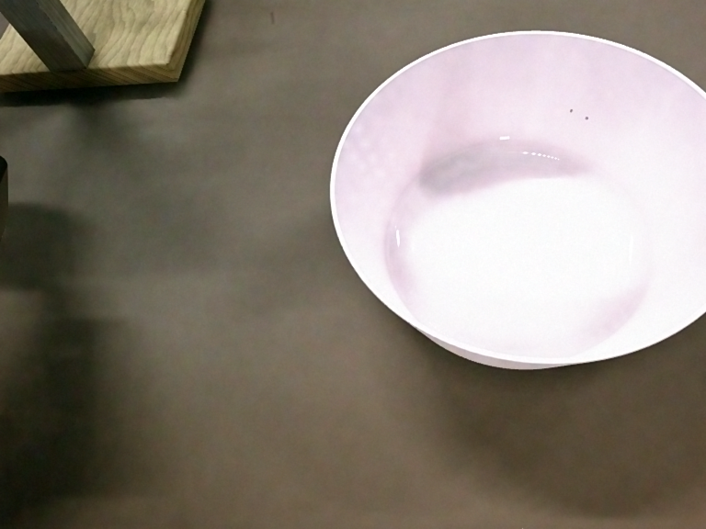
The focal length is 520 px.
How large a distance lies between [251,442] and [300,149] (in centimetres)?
13.0

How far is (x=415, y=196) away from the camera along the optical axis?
214 mm

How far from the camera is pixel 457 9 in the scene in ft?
0.88

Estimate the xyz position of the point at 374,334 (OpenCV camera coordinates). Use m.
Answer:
(0.008, 0.026, 0.194)

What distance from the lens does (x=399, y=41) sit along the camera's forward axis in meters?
0.26

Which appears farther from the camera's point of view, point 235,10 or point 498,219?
point 235,10

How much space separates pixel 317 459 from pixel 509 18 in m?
0.23

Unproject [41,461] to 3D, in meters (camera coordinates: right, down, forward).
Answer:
(-0.114, 0.072, 0.191)

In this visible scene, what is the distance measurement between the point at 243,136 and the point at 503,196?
126mm

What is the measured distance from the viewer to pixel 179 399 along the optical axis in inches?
7.63

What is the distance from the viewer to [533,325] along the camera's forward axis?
0.18 m

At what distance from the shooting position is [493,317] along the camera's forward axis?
186mm

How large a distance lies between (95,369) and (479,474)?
14.9cm

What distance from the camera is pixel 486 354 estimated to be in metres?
0.13

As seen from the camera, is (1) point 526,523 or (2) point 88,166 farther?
(2) point 88,166

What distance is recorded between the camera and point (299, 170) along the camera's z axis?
0.774ft

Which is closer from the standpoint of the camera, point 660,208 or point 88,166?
point 660,208

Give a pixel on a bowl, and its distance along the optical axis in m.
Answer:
(473,171), 0.216 m
